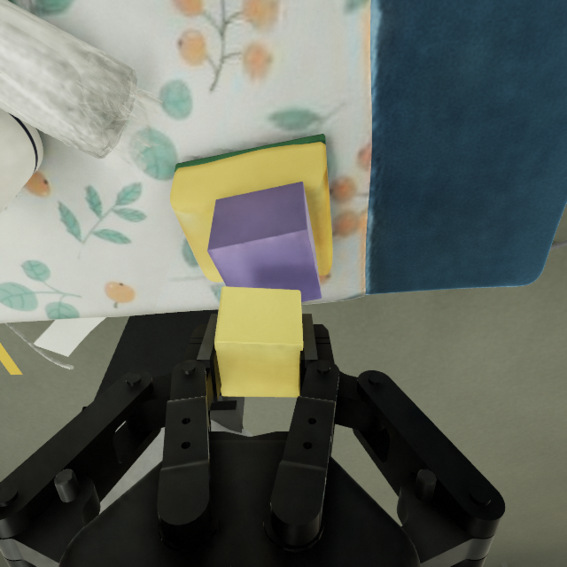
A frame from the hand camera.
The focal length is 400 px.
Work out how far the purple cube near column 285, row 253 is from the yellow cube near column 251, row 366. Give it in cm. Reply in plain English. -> The yellow cube near column 251, row 366 lies at a distance from the purple cube near column 285, row 253 of about 6.8cm.
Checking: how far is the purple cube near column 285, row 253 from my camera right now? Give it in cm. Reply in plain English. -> In camera coordinates, the purple cube near column 285, row 253 has a depth of 20.9cm.
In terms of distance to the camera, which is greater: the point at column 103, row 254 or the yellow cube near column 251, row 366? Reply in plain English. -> Between the point at column 103, row 254 and the yellow cube near column 251, row 366, the more distant from the lens is the point at column 103, row 254.
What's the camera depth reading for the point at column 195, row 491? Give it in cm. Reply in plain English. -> The range from the camera to the point at column 195, row 491 is 9.6cm.
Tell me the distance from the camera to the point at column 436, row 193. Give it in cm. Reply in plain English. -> Looking through the camera, the point at column 436, row 193 is about 27.9cm away.
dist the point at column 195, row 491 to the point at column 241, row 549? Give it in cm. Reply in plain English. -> Between the point at column 195, row 491 and the point at column 241, row 549, the distance is 1.7cm.
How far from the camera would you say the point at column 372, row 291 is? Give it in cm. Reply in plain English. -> Seen from the camera, the point at column 372, row 291 lies at a depth of 33.5cm.
